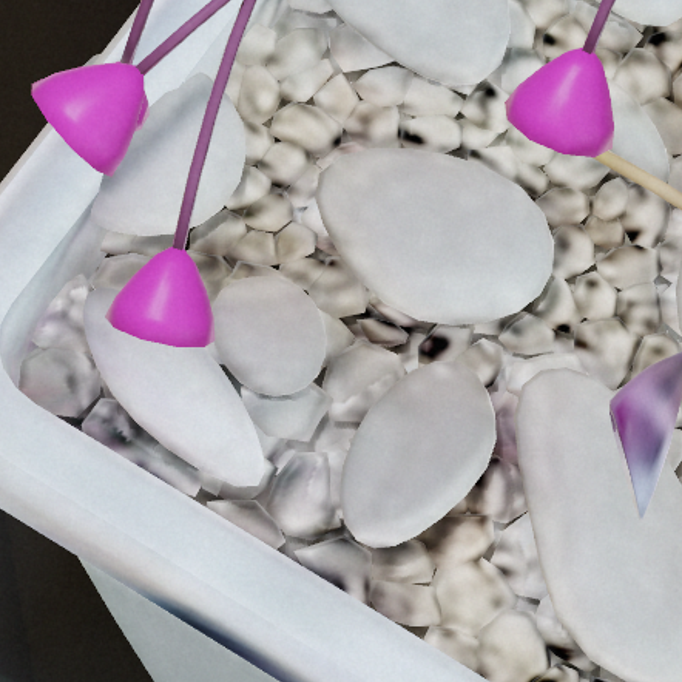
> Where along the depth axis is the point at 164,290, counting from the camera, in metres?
Estimated at 0.360m.
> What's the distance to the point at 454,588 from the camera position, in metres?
Estimated at 0.508m.
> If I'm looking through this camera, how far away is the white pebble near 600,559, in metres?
I'd say 0.502m.
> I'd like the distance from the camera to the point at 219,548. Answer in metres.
I'd say 0.499m.
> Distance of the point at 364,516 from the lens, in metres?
Its depth is about 0.503m.
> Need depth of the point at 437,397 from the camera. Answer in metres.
0.511m or so.
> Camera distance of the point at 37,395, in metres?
Depth: 0.522m.
